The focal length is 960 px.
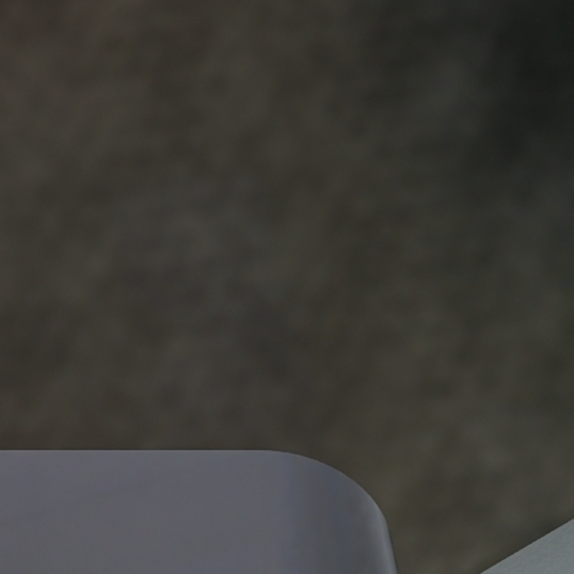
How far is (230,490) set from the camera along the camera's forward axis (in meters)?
0.038

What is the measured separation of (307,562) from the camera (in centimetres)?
3.5

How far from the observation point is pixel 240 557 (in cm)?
3.5

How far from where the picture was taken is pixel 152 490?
1.52 inches

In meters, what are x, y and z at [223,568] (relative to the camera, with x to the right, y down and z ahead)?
(-0.002, 0.010, 0.034)

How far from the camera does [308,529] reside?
0.036 metres

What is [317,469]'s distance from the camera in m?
0.040

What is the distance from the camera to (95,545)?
0.118 ft

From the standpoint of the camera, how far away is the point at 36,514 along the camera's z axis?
0.038 m

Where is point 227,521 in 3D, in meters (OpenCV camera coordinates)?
(-0.002, 0.009, 0.036)

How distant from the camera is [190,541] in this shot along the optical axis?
3.6 cm

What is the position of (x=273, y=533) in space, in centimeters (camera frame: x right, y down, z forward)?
(-0.1, 0.9, 3.6)
